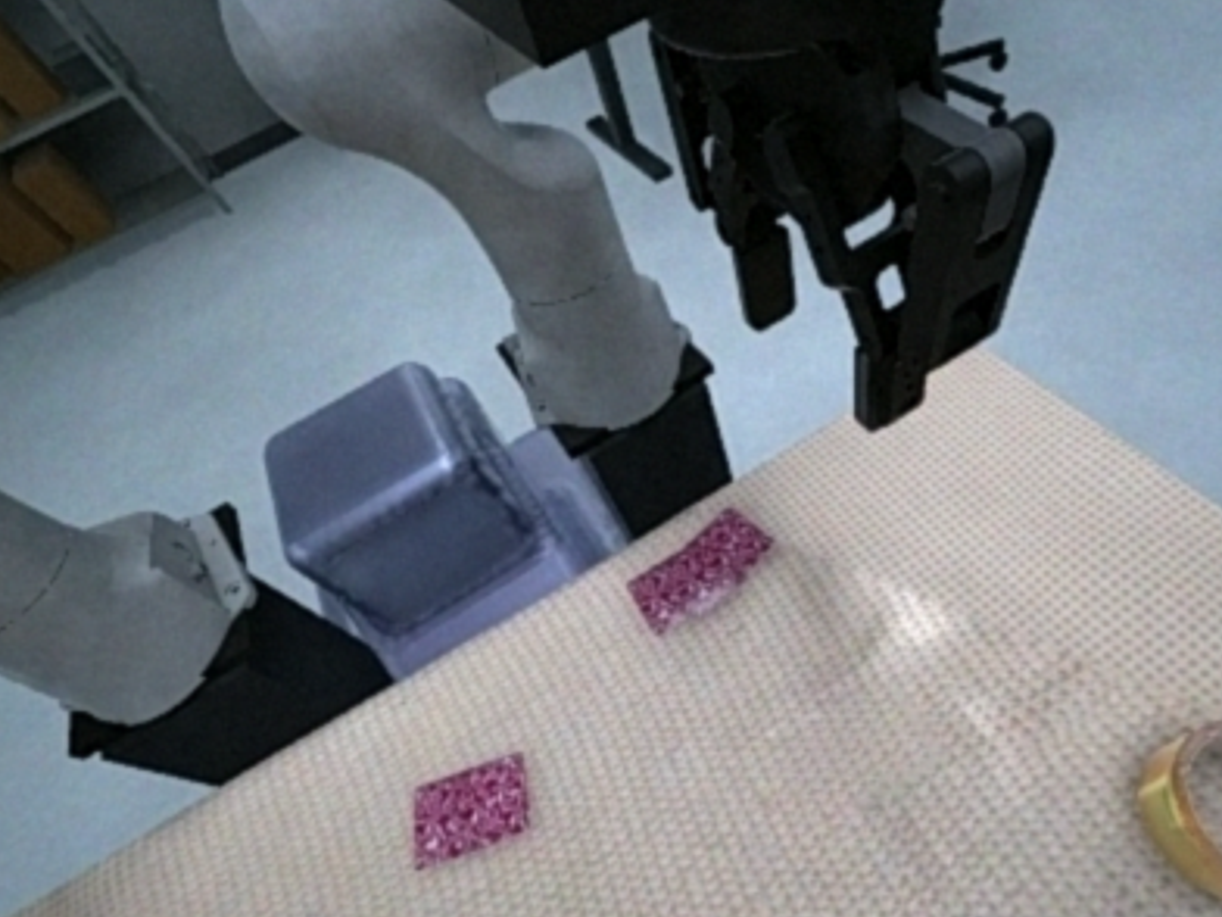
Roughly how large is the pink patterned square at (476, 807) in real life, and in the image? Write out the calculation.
Actual size ≈ 8.5 cm
Endpoints: (414, 829), (526, 790)
Size in the image = √((526 − 414)² + (829 − 790)²) = 119 px
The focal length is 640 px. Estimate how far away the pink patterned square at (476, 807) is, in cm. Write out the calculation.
Depth = focal length × actual size ÷ size in the image = 640 × 8.5 ÷ 119 = 45.7 cm
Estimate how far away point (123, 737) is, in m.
0.564
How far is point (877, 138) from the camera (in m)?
0.141
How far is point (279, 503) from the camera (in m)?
0.641
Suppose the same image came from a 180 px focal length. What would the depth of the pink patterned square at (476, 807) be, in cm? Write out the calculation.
Depth = focal length × actual size ÷ size in the image = 180 × 8.5 ÷ 119 = 12.9 cm
